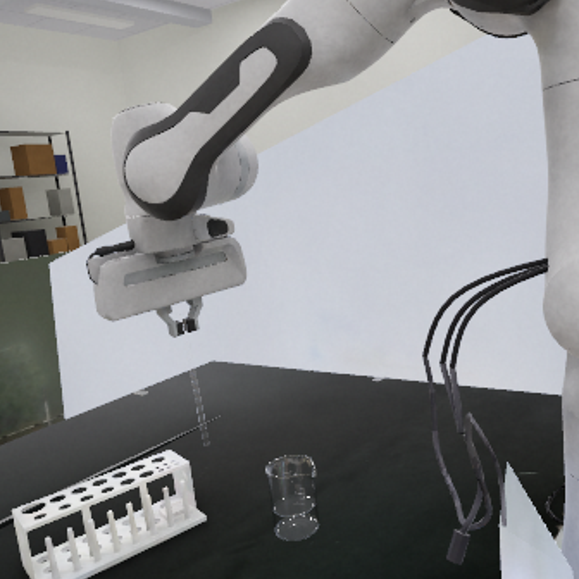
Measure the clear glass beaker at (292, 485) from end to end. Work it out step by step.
Actual size ≈ 11.6 cm
Opposite edges: (288, 455), (301, 539)
Size in pixels = √((301 − 288)² + (539 − 455)²) = 85 px
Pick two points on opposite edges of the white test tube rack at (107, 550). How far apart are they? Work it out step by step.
Actual size ≈ 13.0 cm
Opposite edges: (91, 479), (124, 560)
Size in pixels = √((124 − 91)² + (560 − 479)²) = 87 px
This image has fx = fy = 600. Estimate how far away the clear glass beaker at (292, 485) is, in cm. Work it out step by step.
Distance from the camera = focal length × actual size ÷ size in pixels = 600 × 11.6 ÷ 85 = 81.9 cm
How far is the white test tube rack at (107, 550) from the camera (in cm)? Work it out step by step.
Distance from the camera = focal length × actual size ÷ size in pixels = 600 × 13.0 ÷ 87 = 89.7 cm
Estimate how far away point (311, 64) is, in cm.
59.5
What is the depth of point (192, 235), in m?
0.77
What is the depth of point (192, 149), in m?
0.61
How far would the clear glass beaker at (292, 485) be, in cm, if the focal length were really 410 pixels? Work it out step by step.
Distance from the camera = focal length × actual size ÷ size in pixels = 410 × 11.6 ÷ 85 = 56.0 cm
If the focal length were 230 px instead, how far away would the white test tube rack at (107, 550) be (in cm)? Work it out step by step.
Distance from the camera = focal length × actual size ÷ size in pixels = 230 × 13.0 ÷ 87 = 34.4 cm
